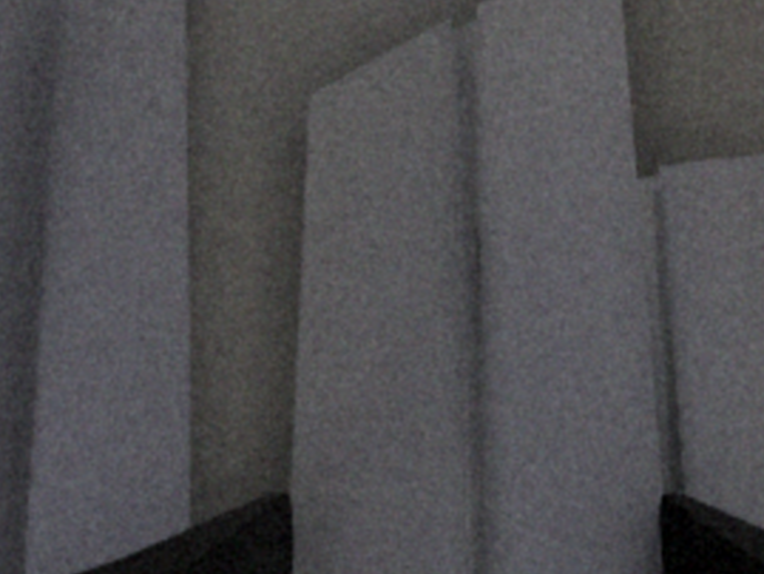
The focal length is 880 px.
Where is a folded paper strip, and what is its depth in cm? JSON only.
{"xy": [509, 271], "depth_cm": 11.3}
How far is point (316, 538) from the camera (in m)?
0.107
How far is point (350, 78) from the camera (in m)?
0.122
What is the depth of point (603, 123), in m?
0.119
